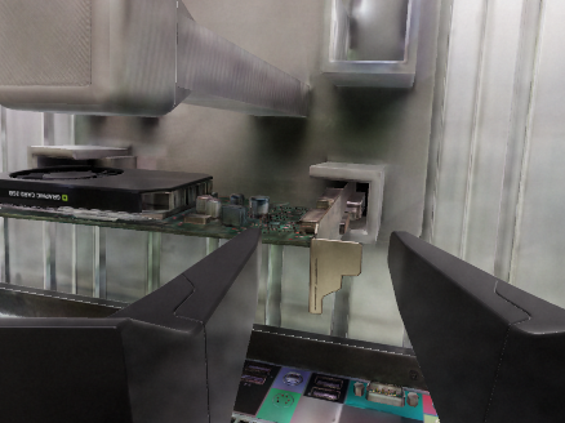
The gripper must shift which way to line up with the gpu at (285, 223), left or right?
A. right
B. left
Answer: B
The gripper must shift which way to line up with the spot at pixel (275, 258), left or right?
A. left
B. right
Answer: A
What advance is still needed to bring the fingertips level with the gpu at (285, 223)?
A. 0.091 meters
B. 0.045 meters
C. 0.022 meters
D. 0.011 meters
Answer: B
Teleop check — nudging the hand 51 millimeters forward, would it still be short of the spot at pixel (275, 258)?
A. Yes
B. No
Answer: A
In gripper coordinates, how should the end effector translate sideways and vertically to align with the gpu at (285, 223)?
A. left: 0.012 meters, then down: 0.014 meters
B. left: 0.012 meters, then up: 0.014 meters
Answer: A
